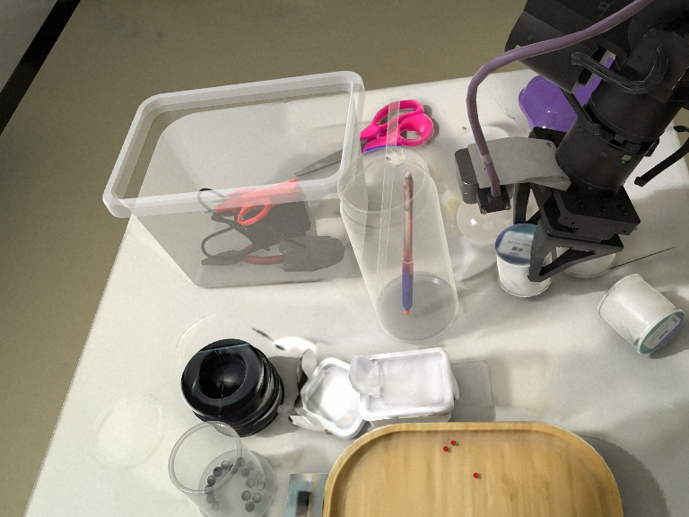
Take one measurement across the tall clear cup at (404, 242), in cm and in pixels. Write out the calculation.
Real size ≈ 7.3 cm
Edges: (356, 259), (444, 229)
Apparent size = sqrt((444 - 356)^2 + (259 - 229)^2) = 93 px
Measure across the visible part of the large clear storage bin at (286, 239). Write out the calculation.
Real size ≈ 19.6 cm
Edges: (230, 85), (242, 283)
Apparent size = sqrt((242 - 230)^2 + (283 - 85)^2) = 198 px
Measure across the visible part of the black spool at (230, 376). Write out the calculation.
Real size ≈ 7.3 cm
Edges: (194, 413), (257, 350)
Apparent size = sqrt((257 - 194)^2 + (413 - 350)^2) = 89 px
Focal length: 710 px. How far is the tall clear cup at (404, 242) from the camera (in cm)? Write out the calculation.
Distance from the camera = focal length * real size / apparent size = 710 * 7.3 / 93 = 55.7 cm
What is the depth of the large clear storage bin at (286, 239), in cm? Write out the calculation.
Distance from the camera = focal length * real size / apparent size = 710 * 19.6 / 198 = 70.3 cm
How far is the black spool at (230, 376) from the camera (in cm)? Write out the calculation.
Distance from the camera = focal length * real size / apparent size = 710 * 7.3 / 89 = 58.2 cm
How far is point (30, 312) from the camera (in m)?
1.837
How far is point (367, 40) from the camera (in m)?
2.264
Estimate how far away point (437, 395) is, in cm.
56.5
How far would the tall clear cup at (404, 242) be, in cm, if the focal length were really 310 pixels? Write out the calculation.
Distance from the camera = focal length * real size / apparent size = 310 * 7.3 / 93 = 24.3 cm
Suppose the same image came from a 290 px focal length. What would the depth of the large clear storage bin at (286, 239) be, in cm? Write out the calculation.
Distance from the camera = focal length * real size / apparent size = 290 * 19.6 / 198 = 28.7 cm
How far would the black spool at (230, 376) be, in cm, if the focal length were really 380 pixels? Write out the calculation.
Distance from the camera = focal length * real size / apparent size = 380 * 7.3 / 89 = 31.2 cm
